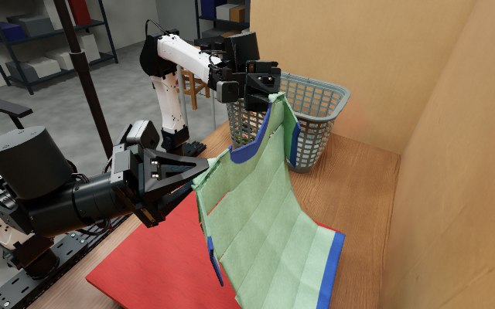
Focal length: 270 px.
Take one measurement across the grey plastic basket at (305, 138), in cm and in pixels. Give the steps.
Actual size ≈ 37.5 cm
Opposite edges: (293, 171), (316, 79)
Size in the image = sqrt((316 - 293)^2 + (171 - 79)^2) = 95 px
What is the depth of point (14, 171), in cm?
26.4
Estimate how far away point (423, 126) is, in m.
0.908
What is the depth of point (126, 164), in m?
0.292
